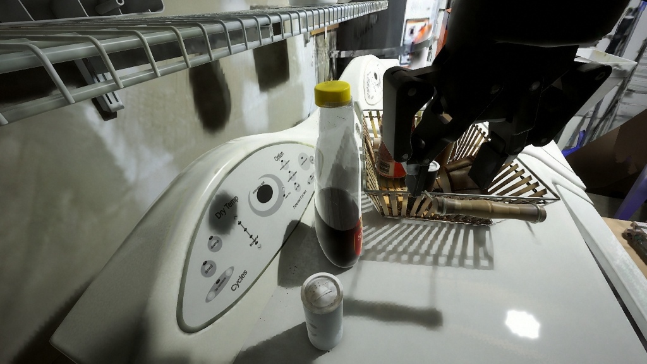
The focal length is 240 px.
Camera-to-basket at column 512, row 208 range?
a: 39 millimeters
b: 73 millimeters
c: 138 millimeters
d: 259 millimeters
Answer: d: 259 millimeters
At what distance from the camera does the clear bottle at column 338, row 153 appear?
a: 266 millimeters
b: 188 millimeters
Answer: a: 266 millimeters
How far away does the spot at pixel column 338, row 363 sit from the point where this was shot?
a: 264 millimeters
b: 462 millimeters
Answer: a: 264 millimeters
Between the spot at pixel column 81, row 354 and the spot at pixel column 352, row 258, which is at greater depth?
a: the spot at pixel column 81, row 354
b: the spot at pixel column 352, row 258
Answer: b: the spot at pixel column 352, row 258
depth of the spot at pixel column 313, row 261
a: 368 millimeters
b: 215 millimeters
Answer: a: 368 millimeters
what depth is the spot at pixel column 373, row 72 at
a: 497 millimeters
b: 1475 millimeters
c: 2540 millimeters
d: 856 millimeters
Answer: d: 856 millimeters
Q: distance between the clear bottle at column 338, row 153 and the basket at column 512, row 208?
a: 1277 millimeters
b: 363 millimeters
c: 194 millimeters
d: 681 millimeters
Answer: c: 194 millimeters
